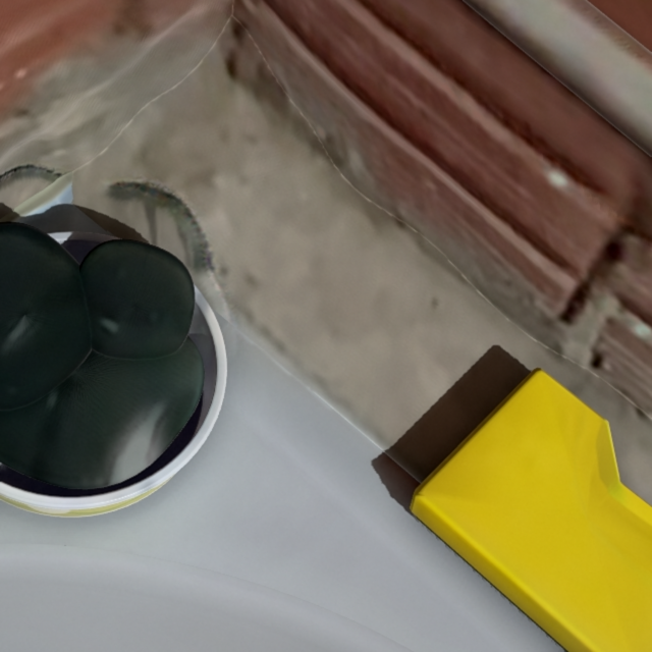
Query: Depth estimate for the yellow block at <579, 553>, please. Answer in a sentence.
Result: Measured from the camera, the yellow block at <579, 553> is 0.56 m away.
Query: From the camera, how far is the spot at <519, 10>? Answer in a sentence.
Result: The distance from the camera to the spot at <519, 10> is 0.47 m.
Query: From the camera, how far is the spot at <607, 439>? Answer in a sentence.
Result: In this image, the depth of the spot at <607, 439> is roughly 0.58 m.
Query: depth from camera for the spot at <551, 575>
Answer in a sentence.
Result: The spot at <551, 575> appears at a camera distance of 0.55 m.
Query: Estimate depth: the spot at <48, 379>. Answer in a sentence.
Result: The estimated depth of the spot at <48, 379> from the camera is 0.58 m.
Query: In this picture, how far from the camera is the spot at <52, 468>? Answer in a sentence.
Result: The range from the camera to the spot at <52, 468> is 0.56 m.
